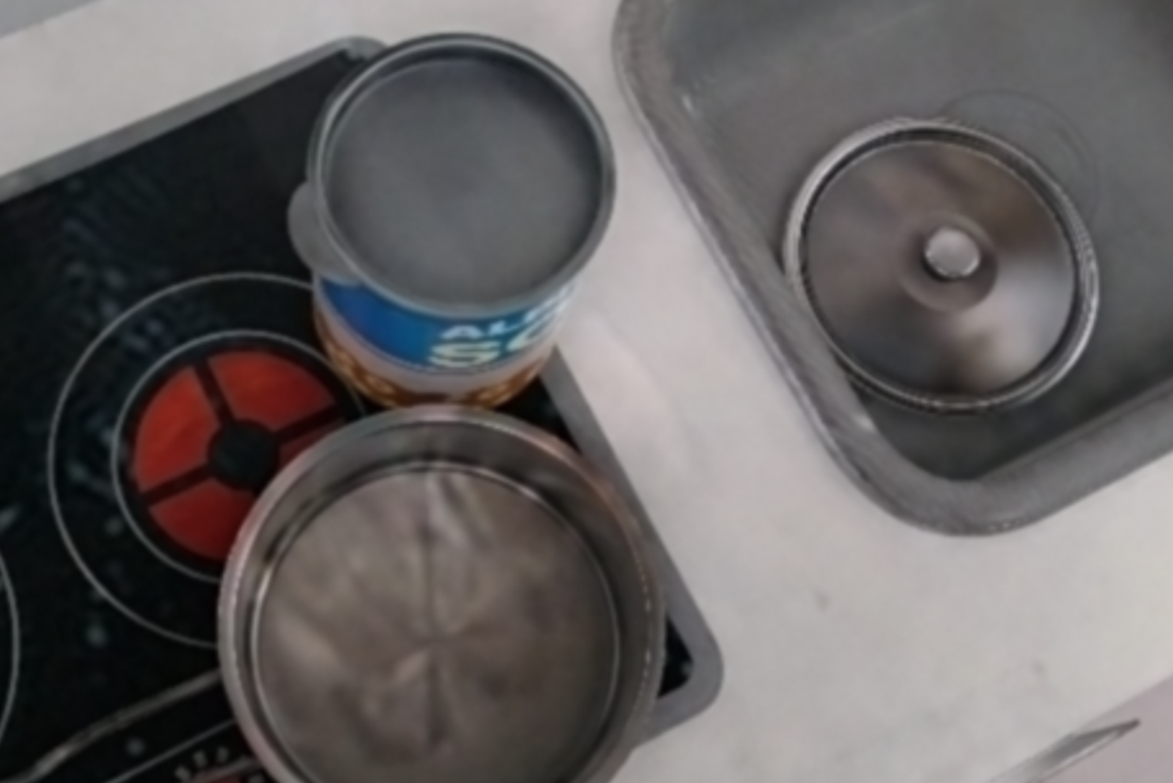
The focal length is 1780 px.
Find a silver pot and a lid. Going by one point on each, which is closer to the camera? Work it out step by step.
Silver pot: at (478, 702), depth ~ 41.0 cm
Lid: at (979, 324), depth ~ 52.5 cm
Compare the depths: 41.0 < 52.5
Answer: silver pot
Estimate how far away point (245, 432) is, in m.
0.429
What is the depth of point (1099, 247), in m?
0.542
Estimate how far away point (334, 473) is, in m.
0.417
